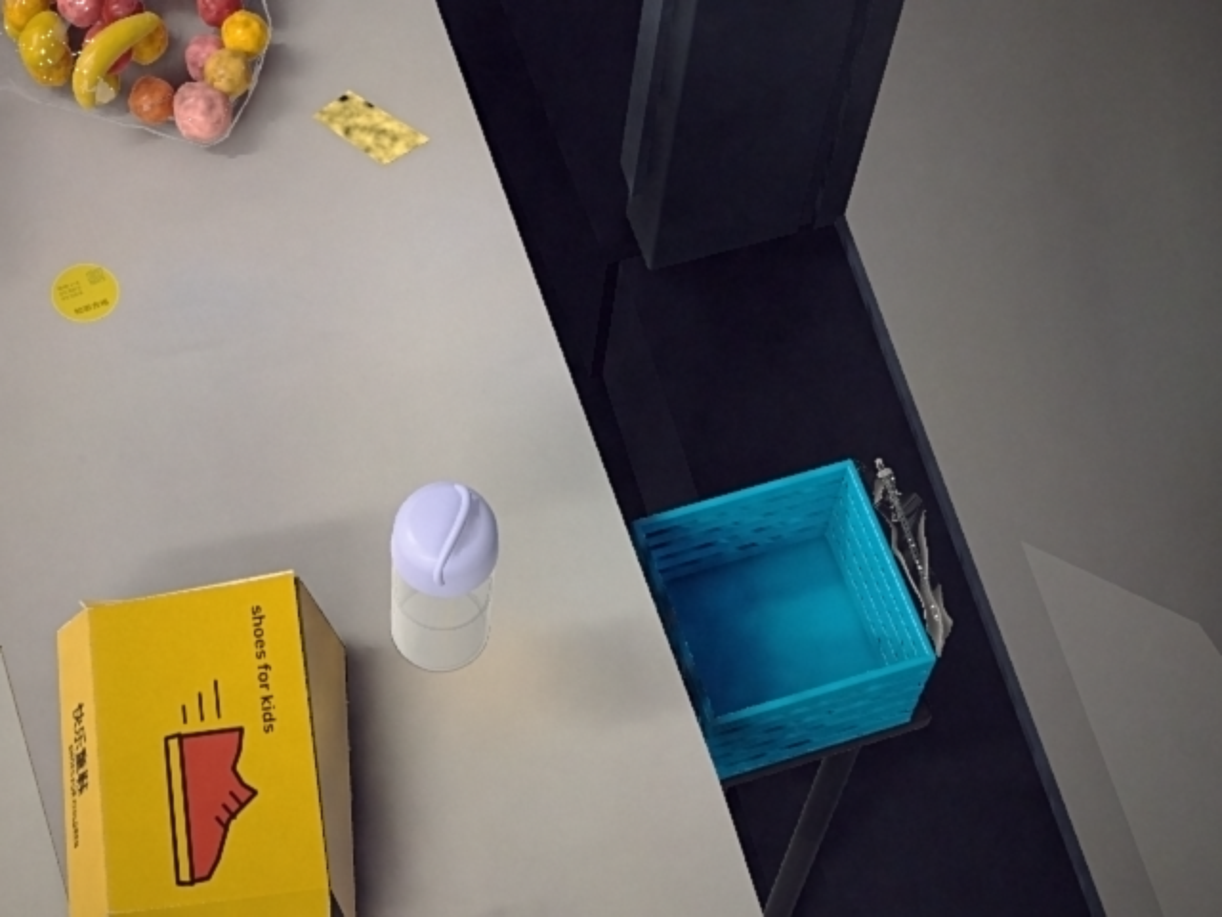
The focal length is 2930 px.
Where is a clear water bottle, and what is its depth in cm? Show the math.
Position in the image: (442, 642)
Edges: (391, 614), (490, 622)
Apparent span = √((490 − 391)² + (622 − 614)²) = 99 px
True span ≈ 6.1 cm
Distance = focal length × true span / apparent span = 2930 × 6.1 / 99 = 180.5 cm
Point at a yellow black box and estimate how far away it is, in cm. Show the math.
Position in the image: (214, 705)
Edges: (63, 754), (313, 742)
Apparent span = √((313 − 63)² + (754 − 742)²) = 250 px
True span ≈ 15.1 cm
Distance = focal length × true span / apparent span = 2930 × 15.1 / 250 = 177.0 cm
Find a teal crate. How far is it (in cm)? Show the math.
Position in the image: (800, 564)
Edges: (765, 483), (844, 741)
Apparent span = √((844 − 765)² + (741 − 483)²) = 270 px
True span ≈ 18.5 cm
Distance = focal length × true span / apparent span = 2930 × 18.5 / 270 = 200.8 cm
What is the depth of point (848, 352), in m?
2.613
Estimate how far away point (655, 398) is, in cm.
261.7
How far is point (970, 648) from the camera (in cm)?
249.0
